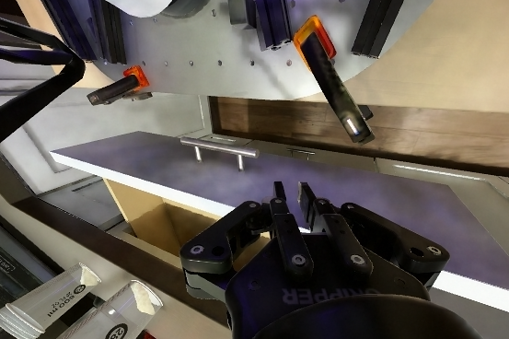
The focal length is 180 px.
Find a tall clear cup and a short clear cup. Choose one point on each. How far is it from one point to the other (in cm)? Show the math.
Tall clear cup: at (130, 308), depth ~ 26.4 cm
Short clear cup: at (36, 304), depth ~ 35.8 cm
Offset in the image plane ~ 27.3 cm
Depth offset = 35.8 - 26.4 = 9.4 cm
Straight-line distance = sqrt(offset in the image plane**2 + depth offset**2) = sqrt(27.3**2 + 9.4**2) = 28.9 cm
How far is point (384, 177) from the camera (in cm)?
24.6
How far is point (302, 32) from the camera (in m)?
0.146
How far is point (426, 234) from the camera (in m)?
0.155
